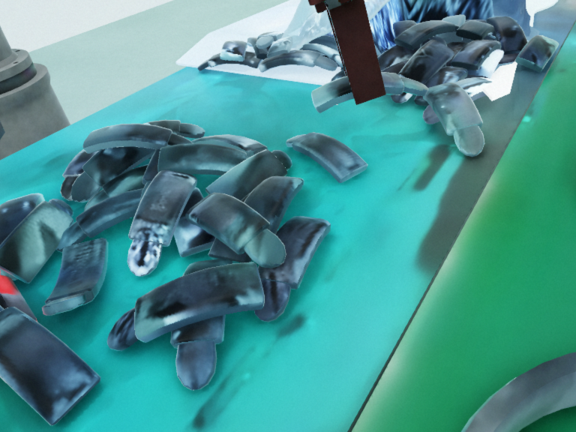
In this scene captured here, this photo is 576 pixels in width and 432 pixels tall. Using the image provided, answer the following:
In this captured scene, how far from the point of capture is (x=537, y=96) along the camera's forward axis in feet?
1.25

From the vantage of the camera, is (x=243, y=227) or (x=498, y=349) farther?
(x=243, y=227)

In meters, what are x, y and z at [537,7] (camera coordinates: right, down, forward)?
(0.309, -0.259, 0.557)

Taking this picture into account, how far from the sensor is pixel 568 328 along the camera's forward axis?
19.9 centimetres

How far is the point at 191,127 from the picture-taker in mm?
363

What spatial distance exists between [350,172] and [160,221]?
127 millimetres

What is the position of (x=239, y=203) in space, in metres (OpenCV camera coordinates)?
(-0.027, -0.007, 0.249)

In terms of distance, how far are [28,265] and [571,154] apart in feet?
1.15

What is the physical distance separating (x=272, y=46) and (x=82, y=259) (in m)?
0.32

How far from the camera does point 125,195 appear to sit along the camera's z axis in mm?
297

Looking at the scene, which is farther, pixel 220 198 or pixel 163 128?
pixel 163 128

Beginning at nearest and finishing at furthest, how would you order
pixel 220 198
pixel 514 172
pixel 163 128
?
1. pixel 220 198
2. pixel 514 172
3. pixel 163 128

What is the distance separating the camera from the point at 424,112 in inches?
14.16

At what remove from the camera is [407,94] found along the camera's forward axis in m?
0.39

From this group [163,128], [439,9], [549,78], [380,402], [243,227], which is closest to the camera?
[380,402]

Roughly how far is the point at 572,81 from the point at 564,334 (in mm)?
292

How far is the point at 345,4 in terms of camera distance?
11.02 inches

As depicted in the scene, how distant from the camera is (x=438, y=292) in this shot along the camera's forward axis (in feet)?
0.74

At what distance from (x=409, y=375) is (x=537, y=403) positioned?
0.05 metres

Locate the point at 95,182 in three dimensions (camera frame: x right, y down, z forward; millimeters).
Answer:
(-134, -23, 318)

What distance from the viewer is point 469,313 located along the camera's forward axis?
21.2 centimetres

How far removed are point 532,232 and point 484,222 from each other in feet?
0.08
